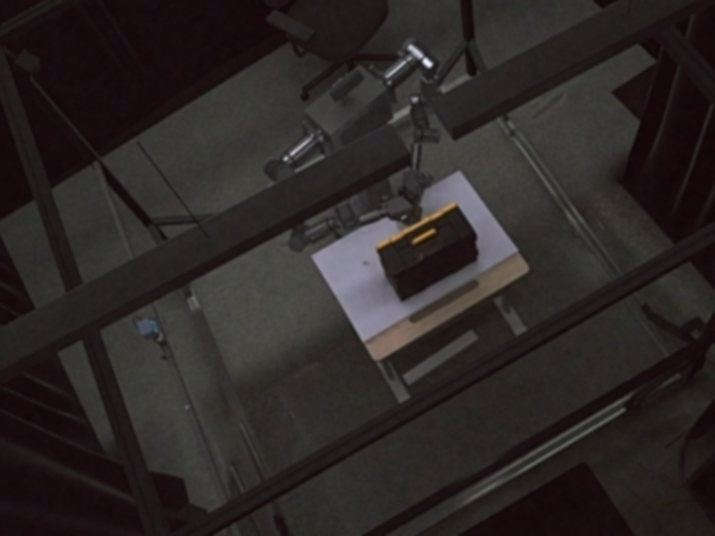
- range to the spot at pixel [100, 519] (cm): 335
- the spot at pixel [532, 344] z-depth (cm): 236
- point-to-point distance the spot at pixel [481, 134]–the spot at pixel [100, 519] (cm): 292
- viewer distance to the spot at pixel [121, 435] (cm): 247
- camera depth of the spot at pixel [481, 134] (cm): 493
